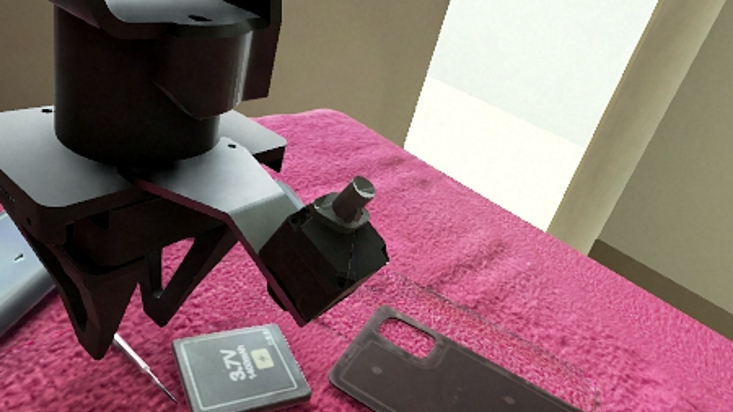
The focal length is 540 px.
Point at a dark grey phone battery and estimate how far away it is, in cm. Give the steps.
Position in the image: (266, 373)
Opposite edges: (182, 386), (294, 357)
Size in pixels = sqrt((294 - 182)^2 + (386 - 357)^2) = 116 px
Actual size ≈ 5.4 cm
Distance = focal length * actual size / size in pixels = 540 * 5.4 / 116 = 25.1 cm
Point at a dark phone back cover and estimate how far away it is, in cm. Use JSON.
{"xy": [469, 391], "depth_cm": 26.7}
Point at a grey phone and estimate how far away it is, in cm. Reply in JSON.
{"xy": [17, 284], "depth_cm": 25.4}
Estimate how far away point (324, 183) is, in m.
0.44
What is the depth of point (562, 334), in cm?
32.5
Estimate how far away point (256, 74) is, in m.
0.19
